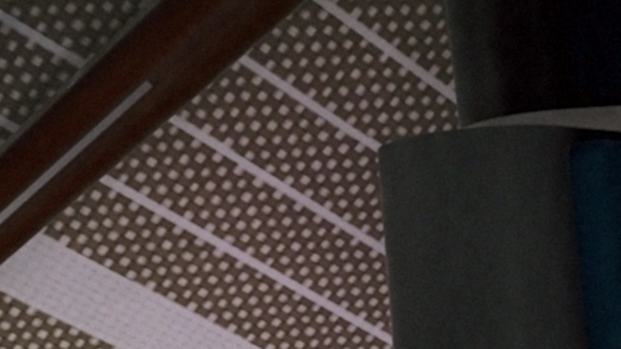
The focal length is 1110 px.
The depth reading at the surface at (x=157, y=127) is 0.120 metres.
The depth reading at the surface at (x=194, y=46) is 0.113 metres.
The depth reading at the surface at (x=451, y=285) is 0.072 metres.
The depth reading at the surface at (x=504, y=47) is 0.104 metres.
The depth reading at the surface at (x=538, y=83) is 0.103 metres.
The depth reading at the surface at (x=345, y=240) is 0.172 metres.
